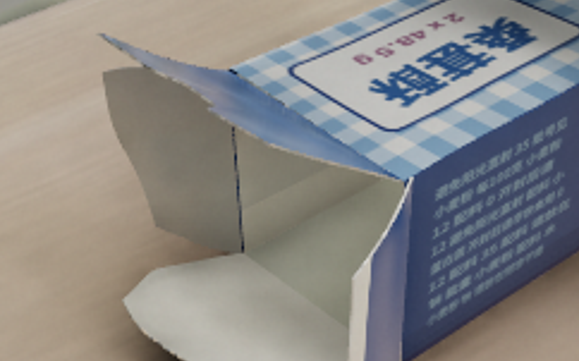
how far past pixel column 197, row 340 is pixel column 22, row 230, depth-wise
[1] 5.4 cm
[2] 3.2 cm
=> 1
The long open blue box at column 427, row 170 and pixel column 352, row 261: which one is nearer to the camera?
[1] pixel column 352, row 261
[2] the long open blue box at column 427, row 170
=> 2
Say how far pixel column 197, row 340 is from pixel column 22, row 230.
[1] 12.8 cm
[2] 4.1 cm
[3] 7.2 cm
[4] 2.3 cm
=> 3
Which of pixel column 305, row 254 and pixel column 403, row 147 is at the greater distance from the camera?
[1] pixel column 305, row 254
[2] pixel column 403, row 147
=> 1
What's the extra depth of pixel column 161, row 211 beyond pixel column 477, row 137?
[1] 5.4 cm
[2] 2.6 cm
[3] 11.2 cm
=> 1
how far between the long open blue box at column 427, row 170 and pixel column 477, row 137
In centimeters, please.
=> 1.3 cm
